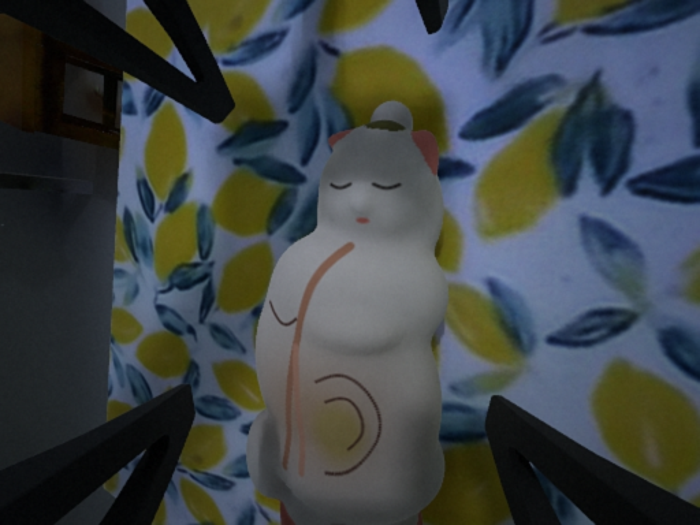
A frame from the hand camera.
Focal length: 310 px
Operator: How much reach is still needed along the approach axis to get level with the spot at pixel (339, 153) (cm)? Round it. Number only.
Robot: 5
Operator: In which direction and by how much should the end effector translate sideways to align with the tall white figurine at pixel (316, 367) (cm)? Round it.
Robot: left 1
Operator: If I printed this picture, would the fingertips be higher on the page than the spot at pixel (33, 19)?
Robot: no
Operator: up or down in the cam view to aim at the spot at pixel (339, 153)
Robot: up
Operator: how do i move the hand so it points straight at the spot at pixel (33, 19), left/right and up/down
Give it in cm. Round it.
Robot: left 9, then up 12
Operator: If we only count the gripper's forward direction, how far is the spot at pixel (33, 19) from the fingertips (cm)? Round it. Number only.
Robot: 3
